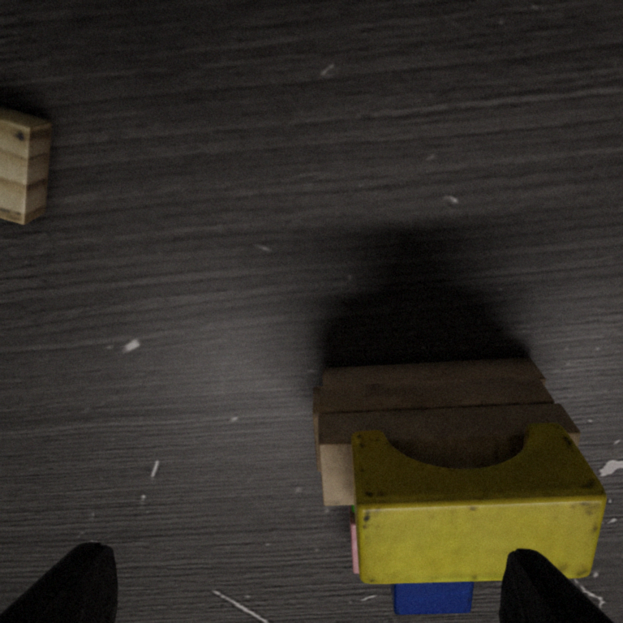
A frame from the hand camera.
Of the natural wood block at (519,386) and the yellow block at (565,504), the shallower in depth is the yellow block.
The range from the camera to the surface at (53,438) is 8 inches.
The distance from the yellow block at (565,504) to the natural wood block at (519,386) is 2 inches.
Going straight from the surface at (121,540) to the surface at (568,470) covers 8 inches.
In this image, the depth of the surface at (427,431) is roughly 6 inches.
